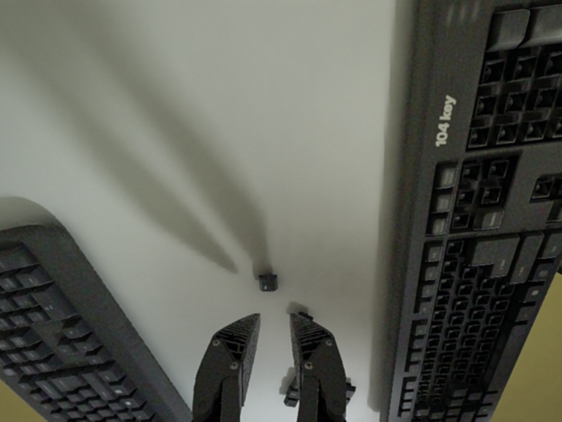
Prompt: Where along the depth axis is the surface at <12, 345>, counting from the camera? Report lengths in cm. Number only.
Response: 20.1

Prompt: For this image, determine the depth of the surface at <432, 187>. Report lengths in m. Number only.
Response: 0.149

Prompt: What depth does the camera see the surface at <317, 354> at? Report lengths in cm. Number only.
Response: 12.6

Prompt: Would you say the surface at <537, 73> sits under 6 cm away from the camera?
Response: No.

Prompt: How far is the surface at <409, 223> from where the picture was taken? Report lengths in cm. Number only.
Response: 16.1

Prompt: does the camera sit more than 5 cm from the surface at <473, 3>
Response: Yes.

